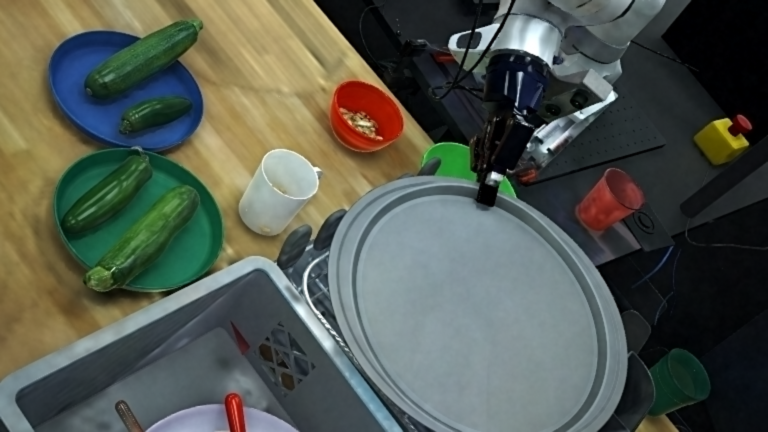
The object referred to as the white mug is roughly 10.6 cm long.
From the image, the width of the thick green pepper at (x=121, y=186) is estimated at 3.8 cm.
Measured from the camera, the long green vegetable at (x=126, y=72) is 99.4 cm away.
The real width of the stop button is roughly 10.2 cm.
Edge to edge, the long green vegetable at (x=126, y=72) spans 4.5 cm.
The large green vegetable at (x=137, y=244) has a width of 4.3 cm.
